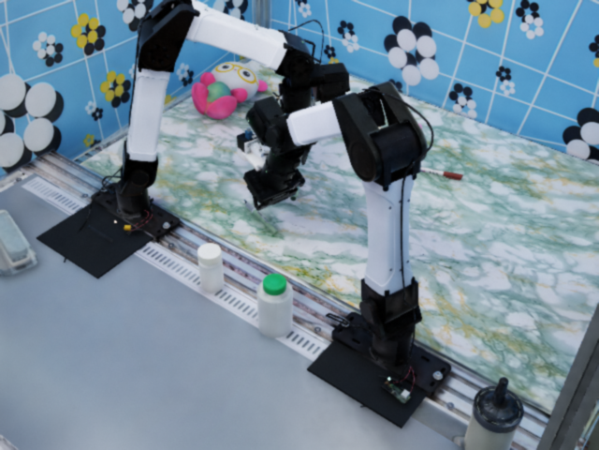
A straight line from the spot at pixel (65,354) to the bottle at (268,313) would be 35 cm long.
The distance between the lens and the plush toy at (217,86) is 175 cm.
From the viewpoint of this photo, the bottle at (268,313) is 119 cm away.
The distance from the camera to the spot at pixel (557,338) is 124 cm.
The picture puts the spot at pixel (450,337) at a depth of 124 cm.
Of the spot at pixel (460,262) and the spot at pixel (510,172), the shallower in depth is the spot at pixel (460,262).
